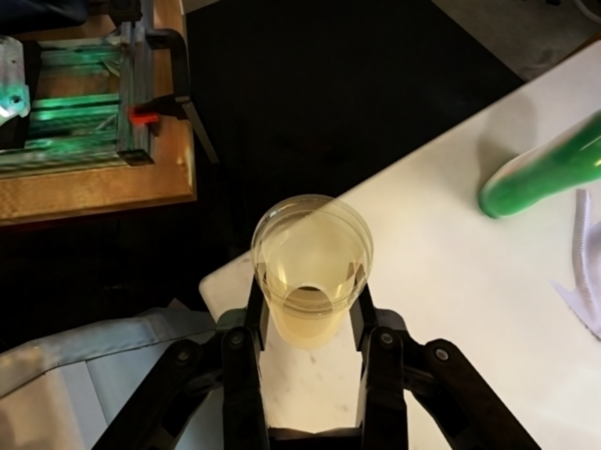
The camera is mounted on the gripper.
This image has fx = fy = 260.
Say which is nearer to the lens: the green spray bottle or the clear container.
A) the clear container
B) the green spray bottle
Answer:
A
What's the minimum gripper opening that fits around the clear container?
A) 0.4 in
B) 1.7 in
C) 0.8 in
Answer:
B
